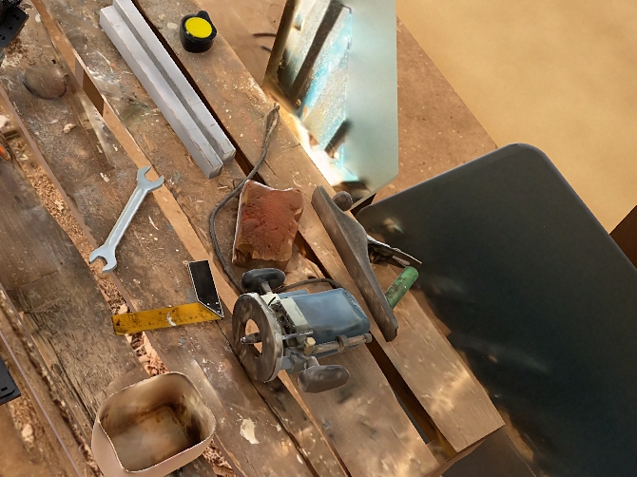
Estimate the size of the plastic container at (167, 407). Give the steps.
Physical size ≈ 19.9 cm
Edge pixels: (95, 458), (204, 399)
Size in the image = √((204 - 95)² + (458 - 399)²) = 124 px
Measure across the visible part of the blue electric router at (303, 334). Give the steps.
Physical size ≈ 22.6 cm
Edge pixels: (232, 316), (354, 348)
Size in the image = √((354 - 232)² + (348 - 316)²) = 126 px
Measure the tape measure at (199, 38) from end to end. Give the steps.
Physical size ≈ 7.9 cm
Edge pixels: (191, 14), (204, 52)
Size in the image = √((204 - 191)² + (52 - 14)²) = 40 px
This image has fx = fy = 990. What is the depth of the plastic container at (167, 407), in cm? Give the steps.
Distance = focal length · physical size / size in the image = 990 · 19.9 / 124 = 158.9 cm
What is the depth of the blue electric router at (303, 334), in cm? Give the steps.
Distance = focal length · physical size / size in the image = 990 · 22.6 / 126 = 177.6 cm
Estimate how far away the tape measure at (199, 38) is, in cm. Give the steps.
Distance = focal length · physical size / size in the image = 990 · 7.9 / 40 = 195.5 cm
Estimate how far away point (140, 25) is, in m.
1.986
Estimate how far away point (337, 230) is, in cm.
186.8
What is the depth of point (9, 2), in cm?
148.8
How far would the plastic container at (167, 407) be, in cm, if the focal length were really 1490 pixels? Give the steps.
Distance = focal length · physical size / size in the image = 1490 · 19.9 / 124 = 239.1 cm
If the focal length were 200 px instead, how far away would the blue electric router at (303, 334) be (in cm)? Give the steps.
Distance = focal length · physical size / size in the image = 200 · 22.6 / 126 = 35.9 cm
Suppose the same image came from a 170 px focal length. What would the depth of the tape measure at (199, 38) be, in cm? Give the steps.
Distance = focal length · physical size / size in the image = 170 · 7.9 / 40 = 33.6 cm
